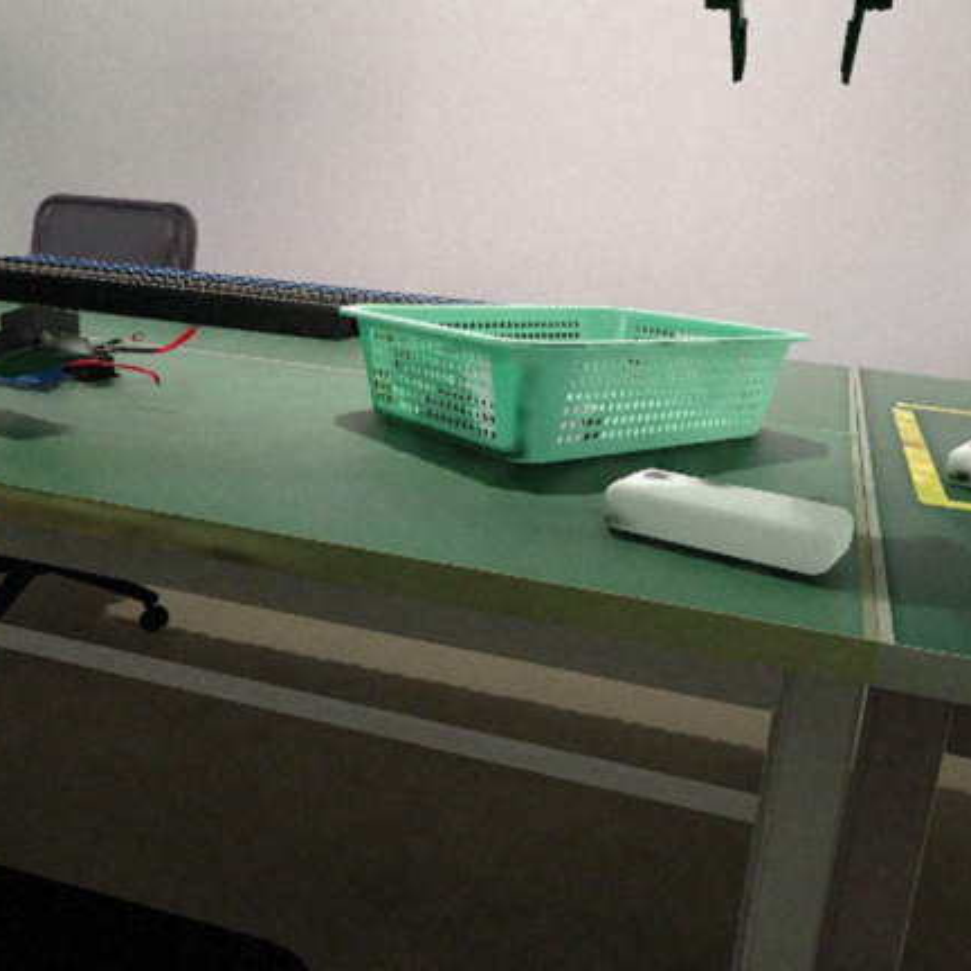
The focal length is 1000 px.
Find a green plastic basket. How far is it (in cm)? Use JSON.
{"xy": [531, 401], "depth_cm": 80.0}
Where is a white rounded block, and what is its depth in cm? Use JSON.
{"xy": [745, 520], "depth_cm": 61.6}
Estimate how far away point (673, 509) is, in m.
0.64
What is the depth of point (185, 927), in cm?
80.4
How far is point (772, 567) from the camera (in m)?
0.62
